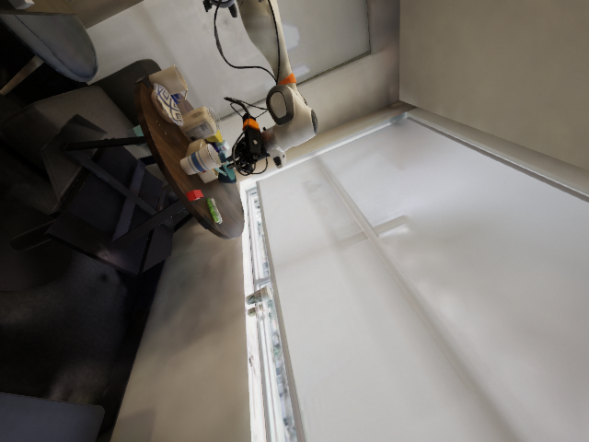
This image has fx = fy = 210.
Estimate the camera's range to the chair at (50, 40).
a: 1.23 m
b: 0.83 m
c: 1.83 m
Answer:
a
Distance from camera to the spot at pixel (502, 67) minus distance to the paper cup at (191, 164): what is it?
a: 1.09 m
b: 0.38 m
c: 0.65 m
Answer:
c
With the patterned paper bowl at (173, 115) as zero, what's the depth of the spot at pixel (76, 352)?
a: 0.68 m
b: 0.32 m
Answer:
b
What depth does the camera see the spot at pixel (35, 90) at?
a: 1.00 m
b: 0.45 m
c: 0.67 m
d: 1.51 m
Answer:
d
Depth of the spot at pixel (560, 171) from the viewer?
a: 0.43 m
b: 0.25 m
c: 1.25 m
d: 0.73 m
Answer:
c
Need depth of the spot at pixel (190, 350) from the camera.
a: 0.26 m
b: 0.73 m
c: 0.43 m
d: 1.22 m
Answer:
d
